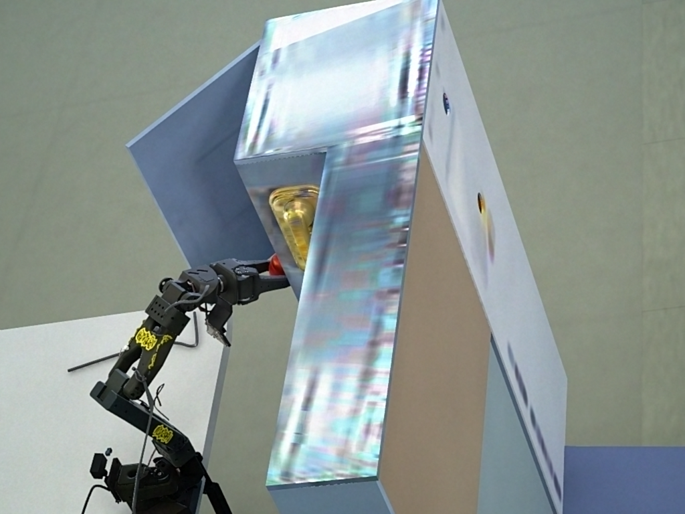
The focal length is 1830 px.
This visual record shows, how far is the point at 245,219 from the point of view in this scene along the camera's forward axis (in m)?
2.540

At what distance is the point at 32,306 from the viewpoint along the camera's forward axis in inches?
165.18

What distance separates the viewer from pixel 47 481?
2.683 m

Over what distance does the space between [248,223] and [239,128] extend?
0.488ft

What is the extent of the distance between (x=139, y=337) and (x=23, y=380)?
515 millimetres

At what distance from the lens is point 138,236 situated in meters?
4.262

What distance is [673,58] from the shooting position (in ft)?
13.562

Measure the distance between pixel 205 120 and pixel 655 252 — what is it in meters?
1.534

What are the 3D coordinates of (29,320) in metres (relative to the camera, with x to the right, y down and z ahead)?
(-0.710, 0.145, 4.162)

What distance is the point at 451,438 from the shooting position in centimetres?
213.9

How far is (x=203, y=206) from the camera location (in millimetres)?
2481

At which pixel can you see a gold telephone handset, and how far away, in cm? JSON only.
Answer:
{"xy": [296, 209], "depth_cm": 226.0}

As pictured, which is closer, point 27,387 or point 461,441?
point 461,441

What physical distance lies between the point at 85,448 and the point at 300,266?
1.808ft

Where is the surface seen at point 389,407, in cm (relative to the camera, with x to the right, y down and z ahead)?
(4.9, 15.7, 190.6)

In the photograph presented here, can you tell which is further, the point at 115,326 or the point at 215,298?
the point at 115,326

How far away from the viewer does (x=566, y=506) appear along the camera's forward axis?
270.4 centimetres

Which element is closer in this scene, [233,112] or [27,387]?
[233,112]
